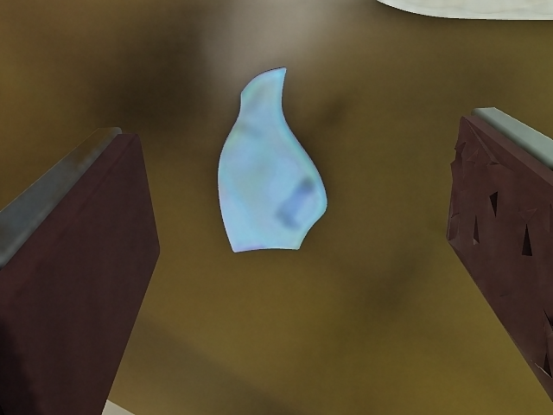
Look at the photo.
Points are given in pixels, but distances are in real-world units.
Going straight from pixel (422, 145) to pixel (422, 316) covers 6.2 centimeters.
Pixel (422, 316) is at a depth of 16.8 centimeters.
The Euclidean distance from pixel (219, 227) to pixel (33, 180) measures 5.7 centimeters.
The real-world distance between pixel (370, 316) and pixel (162, 219) is approximately 7.7 centimeters.
